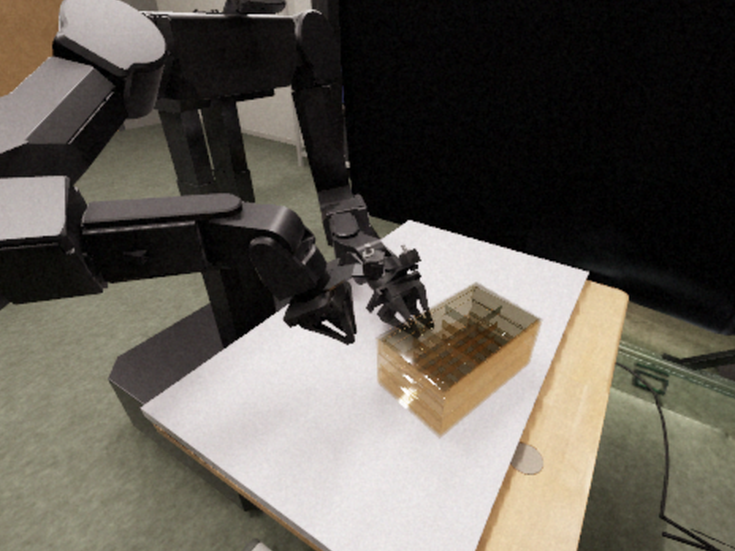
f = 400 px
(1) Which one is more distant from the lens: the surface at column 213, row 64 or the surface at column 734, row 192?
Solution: the surface at column 734, row 192
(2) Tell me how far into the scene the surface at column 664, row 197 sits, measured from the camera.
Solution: 4.4 feet
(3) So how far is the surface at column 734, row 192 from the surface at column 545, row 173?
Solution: 2.0 feet
